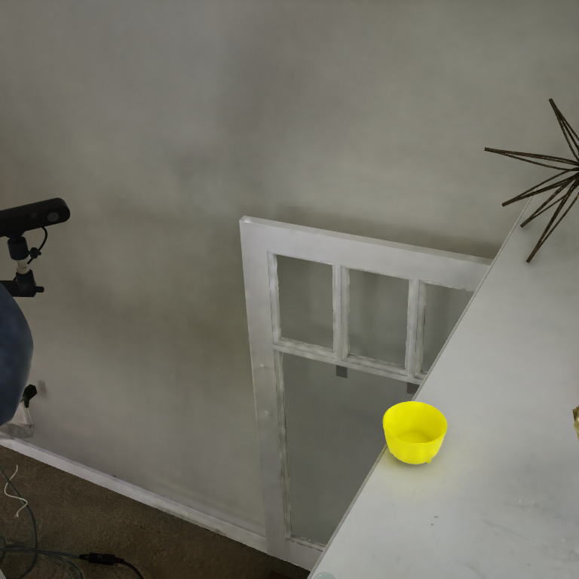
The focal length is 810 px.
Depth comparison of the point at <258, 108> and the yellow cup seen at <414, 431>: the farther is the point at <258, 108>.
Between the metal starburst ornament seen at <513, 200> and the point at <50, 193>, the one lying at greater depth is the point at <50, 193>.
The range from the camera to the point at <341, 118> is 133 centimetres.
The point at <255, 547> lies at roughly 200 centimetres from the camera.
